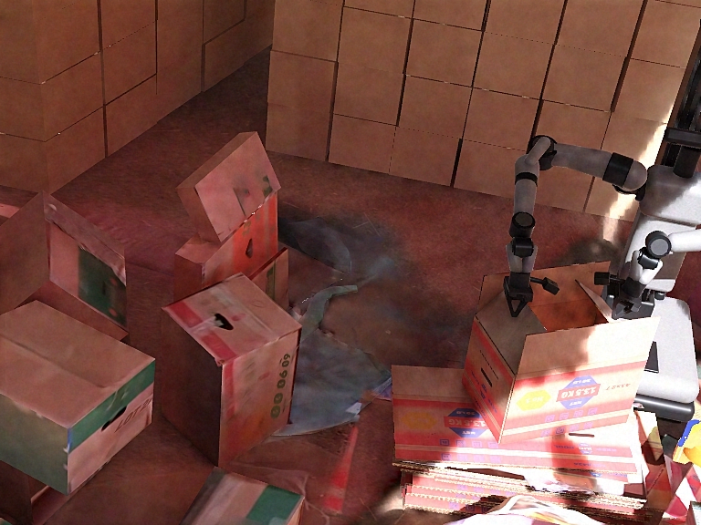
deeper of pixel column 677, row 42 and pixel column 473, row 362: Pixel column 677, row 42.
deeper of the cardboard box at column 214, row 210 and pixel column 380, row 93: Pixel column 380, row 93.
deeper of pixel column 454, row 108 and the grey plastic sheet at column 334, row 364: Pixel column 454, row 108.
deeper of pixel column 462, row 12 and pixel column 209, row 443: Pixel column 462, row 12.
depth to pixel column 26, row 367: 251 cm.
